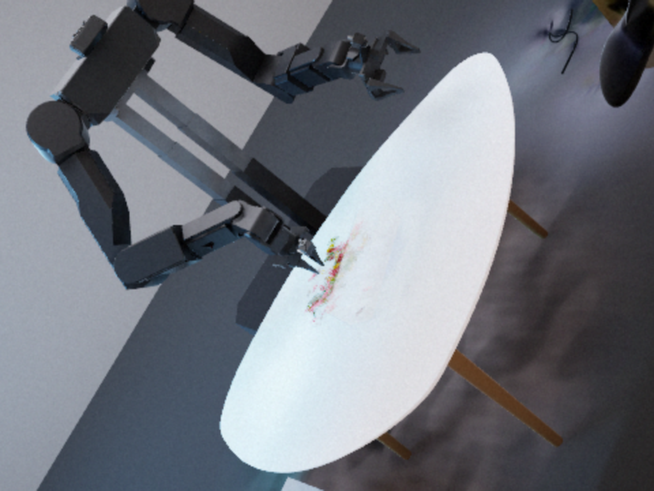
Input: Taking depth into account, what's the distance between the surface at [130, 247] and the surface at [259, 72]? (Unit: metres)
Output: 0.6 metres.
Input: I'm trying to tell which is farther from the camera, the surface at [349, 175] or the surface at [338, 248].
Output: The surface at [349, 175].
Input: Distance, the surface at [463, 363] to the surface at [323, 183]? (Unit: metres)
Output: 1.2 metres.
Input: In three-dimensional space, how far apart are the surface at [338, 248] and the surface at [349, 175]? (Unit: metres)
Output: 0.7 metres.
Input: Between the surface at [463, 363] and the surface at [263, 273], what's closest to the camera?
Output: The surface at [463, 363].
